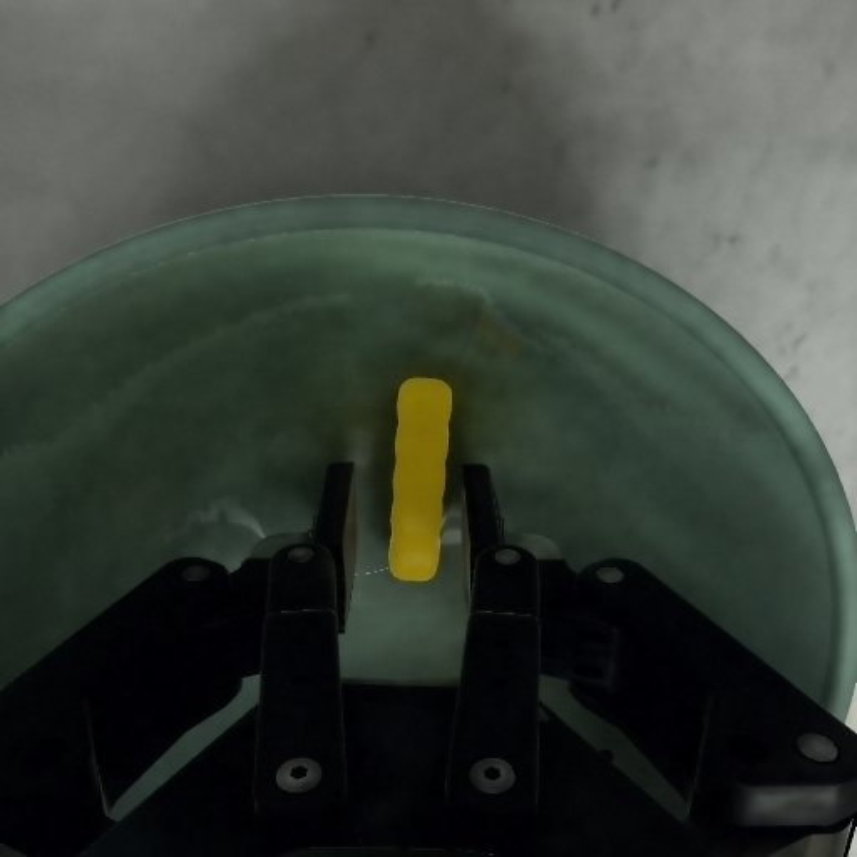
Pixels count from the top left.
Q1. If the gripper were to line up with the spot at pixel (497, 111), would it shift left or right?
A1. right

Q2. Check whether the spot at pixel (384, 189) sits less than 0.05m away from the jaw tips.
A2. no

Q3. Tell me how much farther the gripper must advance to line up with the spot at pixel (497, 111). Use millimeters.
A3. 19mm

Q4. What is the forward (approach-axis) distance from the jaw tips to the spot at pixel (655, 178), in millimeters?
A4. 22mm

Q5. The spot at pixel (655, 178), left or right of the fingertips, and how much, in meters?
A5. 0.055m right

